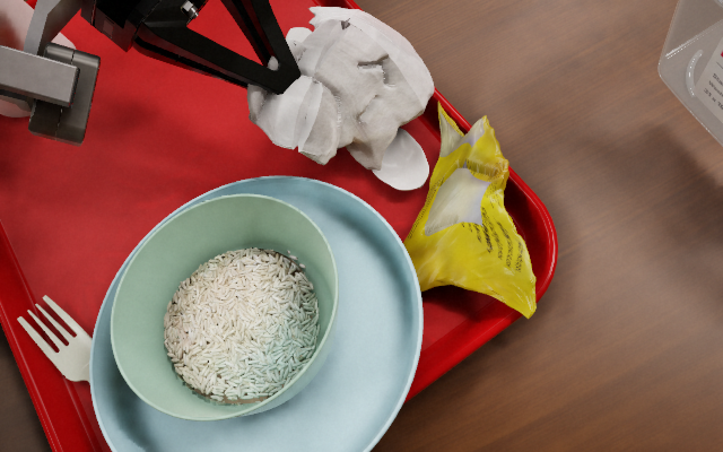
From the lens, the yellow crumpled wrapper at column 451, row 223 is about 324 mm away.
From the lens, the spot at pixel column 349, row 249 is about 342 mm away.
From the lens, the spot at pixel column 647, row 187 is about 346 mm away.
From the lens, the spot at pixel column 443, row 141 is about 356 mm away.
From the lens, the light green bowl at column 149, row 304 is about 319 mm away.
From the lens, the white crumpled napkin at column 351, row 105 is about 326 mm away.
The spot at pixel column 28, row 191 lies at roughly 399 mm from the camera.
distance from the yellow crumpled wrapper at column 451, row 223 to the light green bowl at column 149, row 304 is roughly 173 mm
